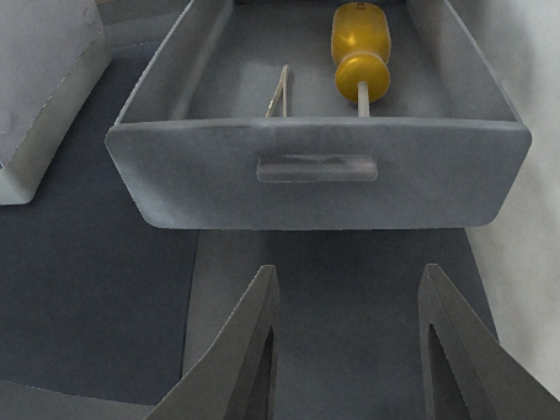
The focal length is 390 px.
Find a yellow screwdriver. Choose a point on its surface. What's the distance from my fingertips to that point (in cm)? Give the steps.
Where the fingertips would meet: pixel (350, 279), depth ≈ 10.2 cm
Yellow screwdriver: pixel (362, 85), depth ≈ 14.8 cm
Forward = object depth - fingertip depth = 14.8 - 10.2 = 4.6 cm
Right of the fingertips ≈ 0.7 cm
Down from the fingertips ≈ -6.4 cm
Distance = sqrt(forward^2 + right^2 + down^2) = sqrt(4.6^2 + 0.7^2 + (-6.4)^2) = 7.9 cm
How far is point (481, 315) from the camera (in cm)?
15.9
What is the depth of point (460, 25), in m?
0.14
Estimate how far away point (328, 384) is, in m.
0.14
